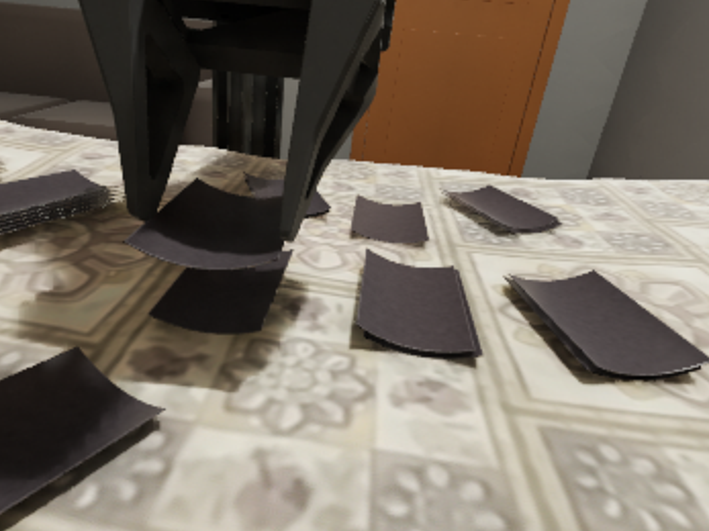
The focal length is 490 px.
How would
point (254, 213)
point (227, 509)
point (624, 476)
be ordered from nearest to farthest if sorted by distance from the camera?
1. point (227, 509)
2. point (624, 476)
3. point (254, 213)

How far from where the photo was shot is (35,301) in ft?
0.673

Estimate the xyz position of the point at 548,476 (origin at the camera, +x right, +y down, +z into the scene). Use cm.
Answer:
(5.8, 6.5, 15.5)

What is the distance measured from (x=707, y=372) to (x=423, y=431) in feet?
0.453

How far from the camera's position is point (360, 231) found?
0.310 m

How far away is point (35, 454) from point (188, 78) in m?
0.147

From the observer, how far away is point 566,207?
412 millimetres

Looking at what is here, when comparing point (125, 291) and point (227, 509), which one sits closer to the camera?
point (227, 509)

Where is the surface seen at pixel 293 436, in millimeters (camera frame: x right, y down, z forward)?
(-20, 54, 154)

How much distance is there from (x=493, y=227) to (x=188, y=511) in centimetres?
28.5

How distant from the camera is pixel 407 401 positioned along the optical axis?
0.581 feet

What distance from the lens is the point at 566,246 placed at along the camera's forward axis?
337mm

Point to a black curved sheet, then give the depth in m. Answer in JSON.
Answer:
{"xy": [223, 223], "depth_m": 0.193}

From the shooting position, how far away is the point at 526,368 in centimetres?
20.9

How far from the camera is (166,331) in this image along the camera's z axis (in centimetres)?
19.6

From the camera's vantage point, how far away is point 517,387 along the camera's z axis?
19.6 centimetres

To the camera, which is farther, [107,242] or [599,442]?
[107,242]

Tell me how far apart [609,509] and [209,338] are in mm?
147
